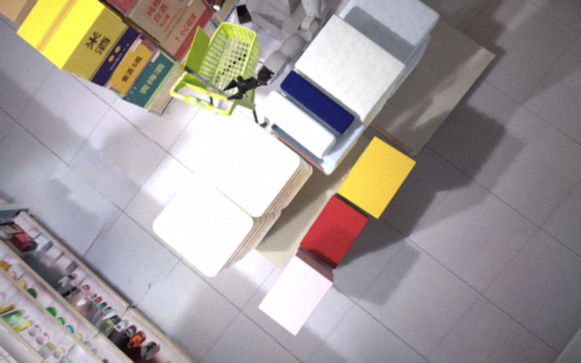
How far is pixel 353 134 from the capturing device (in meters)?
1.630

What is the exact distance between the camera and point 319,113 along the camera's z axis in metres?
1.522

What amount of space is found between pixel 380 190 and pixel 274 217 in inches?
32.27

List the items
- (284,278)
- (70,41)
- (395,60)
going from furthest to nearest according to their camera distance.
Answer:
(70,41) → (284,278) → (395,60)

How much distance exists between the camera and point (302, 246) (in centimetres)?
174.6

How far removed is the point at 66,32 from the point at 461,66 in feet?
7.536

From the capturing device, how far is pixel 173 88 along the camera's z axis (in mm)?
1933

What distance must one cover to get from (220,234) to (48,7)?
4.681 ft

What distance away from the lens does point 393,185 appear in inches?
60.44

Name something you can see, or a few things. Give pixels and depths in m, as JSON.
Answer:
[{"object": "lime green shopping basket", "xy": [194, 66], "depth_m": 1.362}, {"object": "paper roll pack", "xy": [248, 146], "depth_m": 1.624}, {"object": "pale blue tissue pack", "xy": [309, 131], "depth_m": 1.507}]

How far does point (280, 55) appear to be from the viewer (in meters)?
1.807

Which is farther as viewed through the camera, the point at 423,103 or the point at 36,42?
the point at 423,103

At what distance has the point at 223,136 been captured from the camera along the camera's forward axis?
164.0cm

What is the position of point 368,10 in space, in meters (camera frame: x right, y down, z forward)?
(0.373, -0.821, 1.666)

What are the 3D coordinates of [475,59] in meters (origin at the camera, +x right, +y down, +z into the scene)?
(1.203, -0.795, 2.251)

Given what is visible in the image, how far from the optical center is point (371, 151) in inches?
61.00

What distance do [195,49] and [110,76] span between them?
3.198ft

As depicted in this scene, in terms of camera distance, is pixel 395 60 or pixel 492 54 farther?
pixel 492 54
